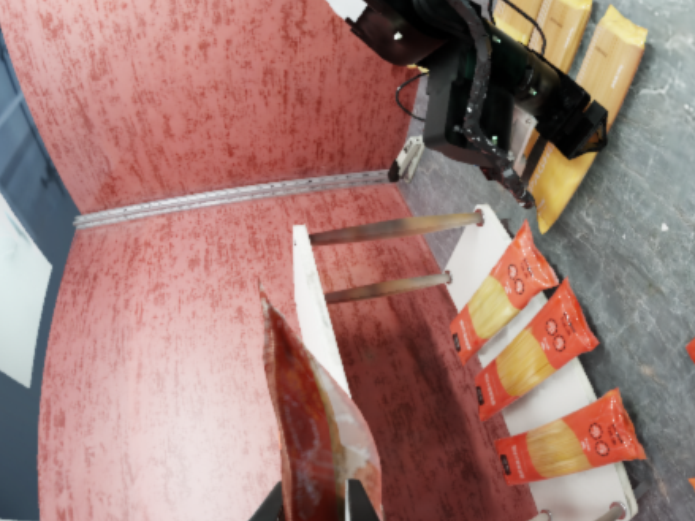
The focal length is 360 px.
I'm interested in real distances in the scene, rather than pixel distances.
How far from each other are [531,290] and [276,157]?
2.318 feet

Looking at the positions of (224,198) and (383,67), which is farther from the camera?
(224,198)

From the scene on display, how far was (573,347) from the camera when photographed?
331 millimetres

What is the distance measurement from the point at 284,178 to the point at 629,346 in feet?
2.87

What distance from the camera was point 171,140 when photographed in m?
0.75

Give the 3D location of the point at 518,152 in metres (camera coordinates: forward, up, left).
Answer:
(0.340, 0.112, -0.183)

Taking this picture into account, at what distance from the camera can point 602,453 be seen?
0.28 meters

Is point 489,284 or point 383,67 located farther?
point 383,67

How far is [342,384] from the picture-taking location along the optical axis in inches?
13.20

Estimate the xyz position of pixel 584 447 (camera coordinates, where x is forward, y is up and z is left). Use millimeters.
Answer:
(306, -214, -270)

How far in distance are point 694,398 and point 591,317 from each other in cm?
18.4

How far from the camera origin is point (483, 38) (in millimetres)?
204

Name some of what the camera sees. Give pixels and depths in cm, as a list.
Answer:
- red spaghetti bag (543, 450): 37.8 cm

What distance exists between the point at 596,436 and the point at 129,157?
1025 millimetres

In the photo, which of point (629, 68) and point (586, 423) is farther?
point (586, 423)

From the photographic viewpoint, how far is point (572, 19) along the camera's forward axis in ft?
0.97

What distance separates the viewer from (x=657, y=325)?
11.56 inches

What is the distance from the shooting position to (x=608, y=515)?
0.26 meters
